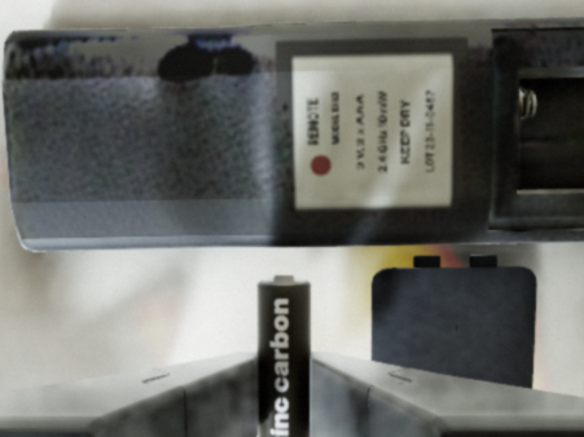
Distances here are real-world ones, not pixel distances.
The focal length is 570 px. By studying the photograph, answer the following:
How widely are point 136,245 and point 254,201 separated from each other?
0.024m

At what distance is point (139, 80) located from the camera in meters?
0.100

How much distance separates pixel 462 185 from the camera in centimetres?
9.9

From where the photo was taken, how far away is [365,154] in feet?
0.324

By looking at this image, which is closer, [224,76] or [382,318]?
[224,76]

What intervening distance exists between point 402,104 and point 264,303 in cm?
4.3

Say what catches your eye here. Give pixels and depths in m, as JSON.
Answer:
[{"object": "matte black remote", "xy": [470, 137], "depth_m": 0.098}]

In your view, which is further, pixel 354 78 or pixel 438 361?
pixel 438 361

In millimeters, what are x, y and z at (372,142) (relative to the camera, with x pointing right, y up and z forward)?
(14, 13, 98)

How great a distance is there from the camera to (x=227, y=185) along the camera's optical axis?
0.334 feet

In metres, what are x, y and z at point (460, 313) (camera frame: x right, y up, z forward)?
(0.035, -0.020, 0.119)

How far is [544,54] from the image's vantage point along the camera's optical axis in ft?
0.326

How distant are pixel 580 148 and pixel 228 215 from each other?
0.070 meters

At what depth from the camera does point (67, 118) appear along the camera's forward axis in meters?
0.101

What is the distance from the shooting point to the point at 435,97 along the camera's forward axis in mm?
98

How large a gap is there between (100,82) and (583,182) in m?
0.094

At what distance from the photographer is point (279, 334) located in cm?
10.3
